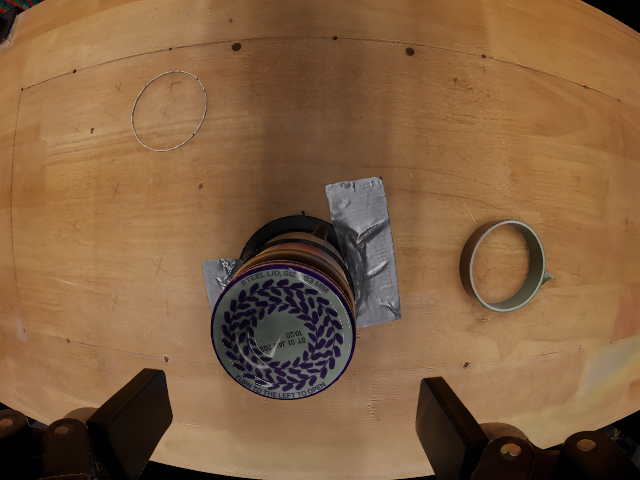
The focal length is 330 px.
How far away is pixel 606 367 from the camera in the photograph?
282mm

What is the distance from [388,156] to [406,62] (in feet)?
0.304

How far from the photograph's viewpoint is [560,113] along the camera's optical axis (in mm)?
259

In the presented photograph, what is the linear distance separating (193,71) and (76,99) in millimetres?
145

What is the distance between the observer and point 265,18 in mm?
254

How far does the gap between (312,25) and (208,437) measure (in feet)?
1.383

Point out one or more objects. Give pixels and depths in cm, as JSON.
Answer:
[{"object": "tape roll", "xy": [531, 282], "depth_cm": 25.8}]

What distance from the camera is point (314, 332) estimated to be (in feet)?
0.452

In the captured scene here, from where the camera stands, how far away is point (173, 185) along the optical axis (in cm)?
26.6

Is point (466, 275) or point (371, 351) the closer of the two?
point (466, 275)

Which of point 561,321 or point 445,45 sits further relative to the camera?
point 561,321

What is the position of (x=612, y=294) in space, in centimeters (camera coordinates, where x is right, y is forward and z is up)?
(35.1, 27.4, -6.5)

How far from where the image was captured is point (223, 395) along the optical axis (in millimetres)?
281

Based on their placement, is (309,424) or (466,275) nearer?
(466,275)

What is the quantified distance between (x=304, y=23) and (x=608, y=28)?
41.6 centimetres

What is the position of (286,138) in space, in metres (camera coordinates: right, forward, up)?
(-0.028, 0.263, 0.085)

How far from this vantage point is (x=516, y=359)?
0.915 feet

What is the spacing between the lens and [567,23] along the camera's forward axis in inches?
9.82
